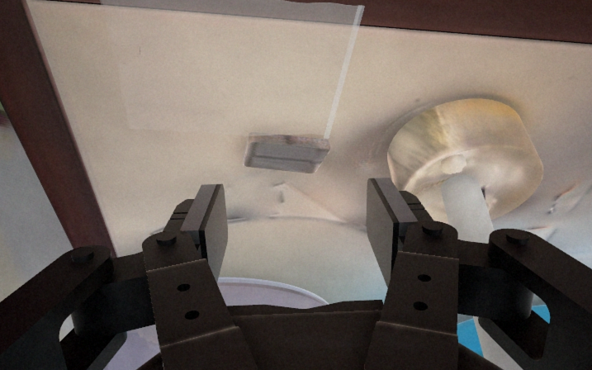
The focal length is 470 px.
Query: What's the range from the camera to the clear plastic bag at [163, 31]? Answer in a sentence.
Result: The camera sees the clear plastic bag at [163, 31] at a depth of 14.1 centimeters.
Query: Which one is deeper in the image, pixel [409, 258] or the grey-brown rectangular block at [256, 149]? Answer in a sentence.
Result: For the grey-brown rectangular block at [256, 149] versus pixel [409, 258], the deeper object is the grey-brown rectangular block at [256, 149].
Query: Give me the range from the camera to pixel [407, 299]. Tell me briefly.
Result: The camera's distance to pixel [407, 299] comes out to 8.2 centimeters.
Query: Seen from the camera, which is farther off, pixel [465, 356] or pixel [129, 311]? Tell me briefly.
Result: For pixel [465, 356] versus pixel [129, 311], the deeper object is pixel [129, 311].
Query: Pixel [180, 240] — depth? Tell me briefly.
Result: From the lens, pixel [180, 240] is about 11.5 centimeters away.
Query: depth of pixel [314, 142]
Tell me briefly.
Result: From the lens, pixel [314, 142] is about 18.7 centimeters away.
